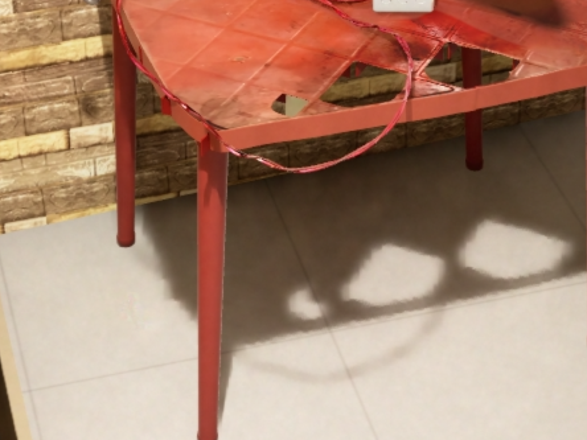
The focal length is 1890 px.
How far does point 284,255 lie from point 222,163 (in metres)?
0.837

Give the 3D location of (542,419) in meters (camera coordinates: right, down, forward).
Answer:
(0.464, 0.371, 3.539)

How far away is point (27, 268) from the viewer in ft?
12.832

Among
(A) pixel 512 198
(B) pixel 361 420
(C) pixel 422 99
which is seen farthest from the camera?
(A) pixel 512 198

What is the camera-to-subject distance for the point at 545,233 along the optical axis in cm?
396.9

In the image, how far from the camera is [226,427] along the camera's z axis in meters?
3.538

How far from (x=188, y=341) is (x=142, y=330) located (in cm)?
9.9

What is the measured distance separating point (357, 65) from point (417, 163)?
1009 millimetres

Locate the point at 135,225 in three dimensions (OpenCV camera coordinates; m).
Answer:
(-0.336, 0.011, 4.018)

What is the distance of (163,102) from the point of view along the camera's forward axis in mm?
3093

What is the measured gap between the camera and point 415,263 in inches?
153.54

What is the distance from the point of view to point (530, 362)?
3660 mm

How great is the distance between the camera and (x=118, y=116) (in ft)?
12.321

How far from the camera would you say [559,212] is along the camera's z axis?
4.024 metres

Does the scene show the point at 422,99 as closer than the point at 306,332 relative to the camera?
Yes

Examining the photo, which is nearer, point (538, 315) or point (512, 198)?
point (538, 315)

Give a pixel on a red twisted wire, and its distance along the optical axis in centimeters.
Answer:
(208, 126), 299.3 centimeters

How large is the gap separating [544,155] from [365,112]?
1.208 meters
